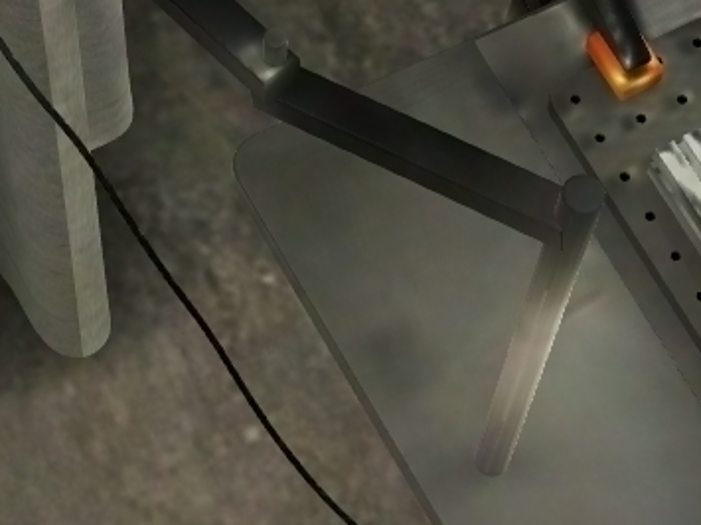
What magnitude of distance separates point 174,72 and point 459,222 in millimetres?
1168

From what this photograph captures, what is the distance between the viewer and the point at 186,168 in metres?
2.554

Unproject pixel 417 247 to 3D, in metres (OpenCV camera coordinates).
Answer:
(0.035, -0.008, 1.449)

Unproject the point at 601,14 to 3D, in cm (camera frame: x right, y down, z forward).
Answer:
(13.1, -12.9, 146.2)

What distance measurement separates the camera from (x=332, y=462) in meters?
2.450

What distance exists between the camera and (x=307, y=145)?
146.8 cm

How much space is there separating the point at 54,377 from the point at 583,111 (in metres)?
1.077

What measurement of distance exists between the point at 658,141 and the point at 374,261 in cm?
16.4

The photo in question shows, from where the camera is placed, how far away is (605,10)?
146.1 cm

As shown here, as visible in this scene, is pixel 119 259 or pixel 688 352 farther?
pixel 119 259

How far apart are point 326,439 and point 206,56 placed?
0.393 metres

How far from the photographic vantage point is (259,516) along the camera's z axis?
242.5 centimetres

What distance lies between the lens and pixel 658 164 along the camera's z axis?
144.1cm

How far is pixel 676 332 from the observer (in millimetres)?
1438

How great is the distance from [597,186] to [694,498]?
32.6 centimetres

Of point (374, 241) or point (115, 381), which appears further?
point (115, 381)

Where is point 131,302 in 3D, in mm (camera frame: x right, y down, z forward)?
(-196, 36, 2497)

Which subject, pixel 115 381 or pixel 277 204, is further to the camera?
pixel 115 381

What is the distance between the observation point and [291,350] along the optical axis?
2.490 m

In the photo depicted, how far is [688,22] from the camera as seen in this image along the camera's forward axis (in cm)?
151.4

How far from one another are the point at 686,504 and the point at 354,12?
129.0 cm
